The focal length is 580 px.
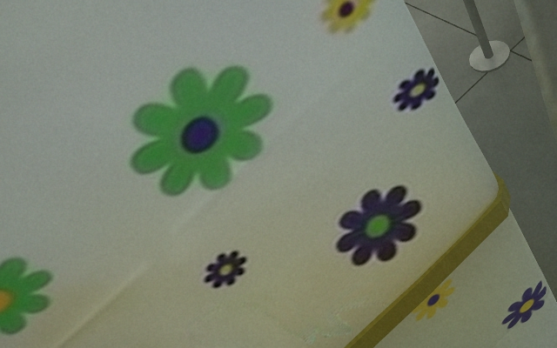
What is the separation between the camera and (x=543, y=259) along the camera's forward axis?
1137 mm

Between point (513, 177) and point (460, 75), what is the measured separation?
349 mm

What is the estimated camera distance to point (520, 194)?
1.24m

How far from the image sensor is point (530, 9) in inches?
11.30

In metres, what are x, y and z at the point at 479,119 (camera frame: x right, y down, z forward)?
(0.482, -0.130, 1.390)

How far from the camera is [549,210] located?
118.5 cm

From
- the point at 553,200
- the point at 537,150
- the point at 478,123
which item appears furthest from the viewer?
the point at 478,123

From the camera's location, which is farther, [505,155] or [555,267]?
[505,155]

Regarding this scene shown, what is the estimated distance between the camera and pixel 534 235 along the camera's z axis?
1.17 m

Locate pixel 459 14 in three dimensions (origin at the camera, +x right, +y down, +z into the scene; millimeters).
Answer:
(502, -444, 1615)

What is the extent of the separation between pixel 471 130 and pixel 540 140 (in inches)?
6.30

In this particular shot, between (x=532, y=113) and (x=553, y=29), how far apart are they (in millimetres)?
1123

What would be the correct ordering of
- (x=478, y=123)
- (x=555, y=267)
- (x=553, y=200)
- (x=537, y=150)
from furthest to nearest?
(x=478, y=123), (x=537, y=150), (x=553, y=200), (x=555, y=267)

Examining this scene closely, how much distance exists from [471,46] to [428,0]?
0.26 m

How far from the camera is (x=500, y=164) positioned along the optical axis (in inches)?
51.06

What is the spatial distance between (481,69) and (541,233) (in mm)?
483

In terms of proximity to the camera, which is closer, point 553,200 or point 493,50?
point 553,200

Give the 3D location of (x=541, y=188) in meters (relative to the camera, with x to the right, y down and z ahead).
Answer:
(0.552, 0.030, 1.218)

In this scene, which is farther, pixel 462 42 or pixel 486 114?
pixel 462 42

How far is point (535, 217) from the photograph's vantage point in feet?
3.91

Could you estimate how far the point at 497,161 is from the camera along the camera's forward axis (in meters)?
1.31

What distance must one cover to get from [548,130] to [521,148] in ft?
0.23

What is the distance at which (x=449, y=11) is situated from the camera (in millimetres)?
1639
